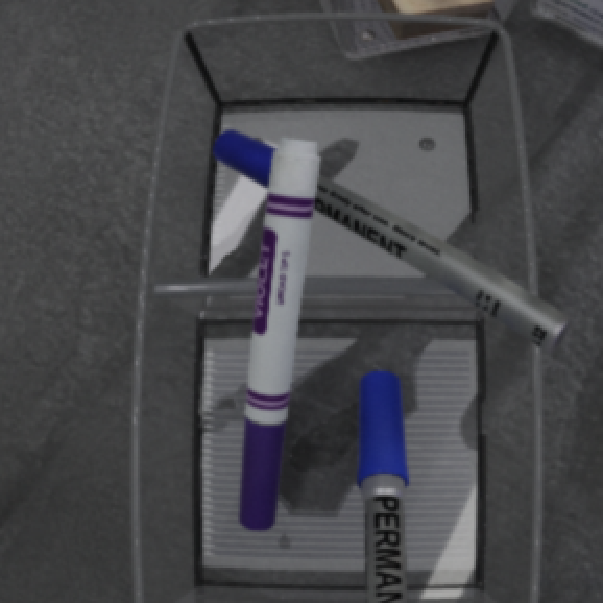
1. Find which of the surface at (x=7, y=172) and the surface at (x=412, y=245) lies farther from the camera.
Looking at the surface at (x=7, y=172) and the surface at (x=412, y=245), the one further back is the surface at (x=7, y=172).
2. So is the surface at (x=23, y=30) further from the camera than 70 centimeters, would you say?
no
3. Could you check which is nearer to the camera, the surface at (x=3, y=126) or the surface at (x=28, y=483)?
From the camera's viewpoint, the closer of the surface at (x=3, y=126) and the surface at (x=28, y=483) is the surface at (x=28, y=483).
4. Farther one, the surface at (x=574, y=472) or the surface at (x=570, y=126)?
Depth comparison of the surface at (x=574, y=472) and the surface at (x=570, y=126): the farther is the surface at (x=570, y=126).
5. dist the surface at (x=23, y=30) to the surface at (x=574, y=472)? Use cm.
The direct distance between the surface at (x=23, y=30) and the surface at (x=574, y=472) works out to 38 centimeters.
